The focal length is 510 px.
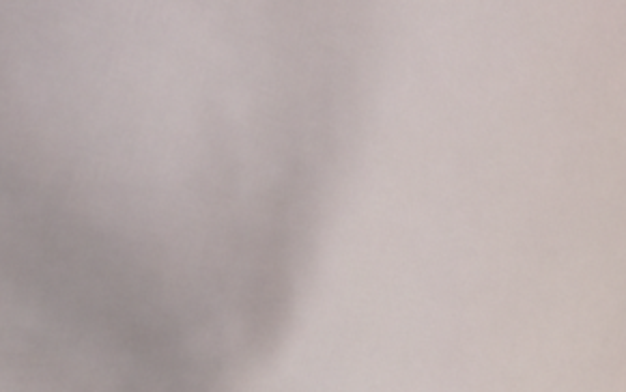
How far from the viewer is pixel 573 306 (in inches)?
9.37

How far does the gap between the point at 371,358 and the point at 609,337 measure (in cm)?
20.1

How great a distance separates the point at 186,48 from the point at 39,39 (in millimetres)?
25

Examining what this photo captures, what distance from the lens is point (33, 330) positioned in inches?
3.41

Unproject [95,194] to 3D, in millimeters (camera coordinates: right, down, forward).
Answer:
(-38, 0, 92)

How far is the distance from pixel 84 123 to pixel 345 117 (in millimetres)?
62

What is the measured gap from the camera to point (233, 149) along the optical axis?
0.359 ft

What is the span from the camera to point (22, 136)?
0.084 m

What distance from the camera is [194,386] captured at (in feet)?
0.353

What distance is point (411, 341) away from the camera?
0.514ft

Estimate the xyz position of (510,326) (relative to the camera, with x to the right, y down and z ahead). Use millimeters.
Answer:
(79, 52, 199)

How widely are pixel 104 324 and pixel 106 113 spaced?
3.8 centimetres

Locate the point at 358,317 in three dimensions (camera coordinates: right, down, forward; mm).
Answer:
(13, 34, 140)

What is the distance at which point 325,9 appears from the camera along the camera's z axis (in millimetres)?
123

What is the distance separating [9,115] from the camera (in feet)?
0.272

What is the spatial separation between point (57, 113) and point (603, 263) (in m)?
0.260

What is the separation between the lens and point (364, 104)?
13.4cm
